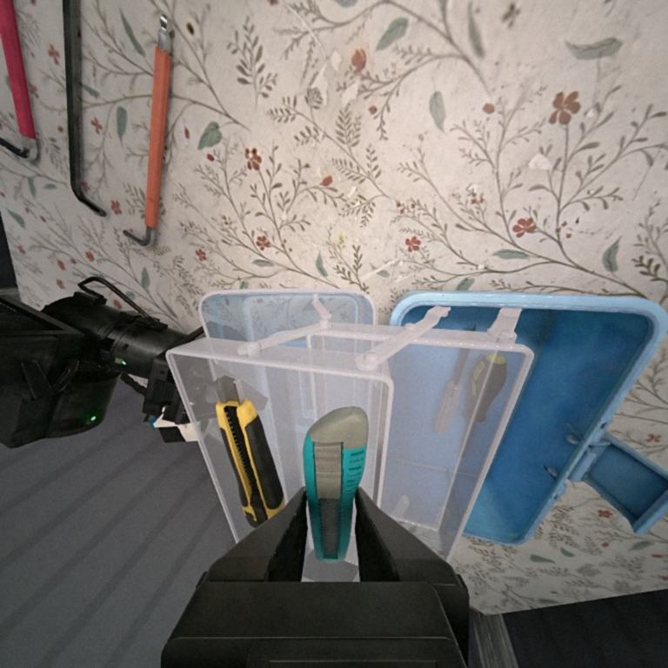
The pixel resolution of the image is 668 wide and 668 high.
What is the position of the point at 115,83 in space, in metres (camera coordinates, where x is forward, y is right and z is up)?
(0.200, -0.224, 0.257)

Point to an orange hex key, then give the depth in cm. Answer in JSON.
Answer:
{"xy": [158, 105], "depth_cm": 19.0}

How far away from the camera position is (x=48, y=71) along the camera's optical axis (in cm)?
21.1

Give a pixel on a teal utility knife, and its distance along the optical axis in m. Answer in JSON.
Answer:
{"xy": [348, 429], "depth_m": 0.092}

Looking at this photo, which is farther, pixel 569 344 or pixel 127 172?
pixel 127 172

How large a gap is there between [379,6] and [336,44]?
0.035m

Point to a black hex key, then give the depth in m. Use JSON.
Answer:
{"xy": [75, 131], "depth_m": 0.222}

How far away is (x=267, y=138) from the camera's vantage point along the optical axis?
0.188 meters

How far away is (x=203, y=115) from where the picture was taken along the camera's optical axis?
193 mm

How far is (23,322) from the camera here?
0.131 meters

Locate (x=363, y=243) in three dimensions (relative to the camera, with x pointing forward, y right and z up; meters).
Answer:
(0.202, 0.030, 0.094)

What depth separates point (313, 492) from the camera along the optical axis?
0.368 ft

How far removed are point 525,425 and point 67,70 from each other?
23.47 inches

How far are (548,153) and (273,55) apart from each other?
0.236m

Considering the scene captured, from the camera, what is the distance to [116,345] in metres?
0.179

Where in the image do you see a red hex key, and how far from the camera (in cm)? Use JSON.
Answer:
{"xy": [17, 77], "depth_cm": 21.3}

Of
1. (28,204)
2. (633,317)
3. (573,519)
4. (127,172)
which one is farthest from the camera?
(28,204)

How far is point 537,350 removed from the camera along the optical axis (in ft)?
0.642

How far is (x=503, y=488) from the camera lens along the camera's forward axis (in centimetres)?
23.5

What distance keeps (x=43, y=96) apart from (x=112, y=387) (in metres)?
0.340

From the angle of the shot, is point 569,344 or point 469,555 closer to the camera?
point 569,344
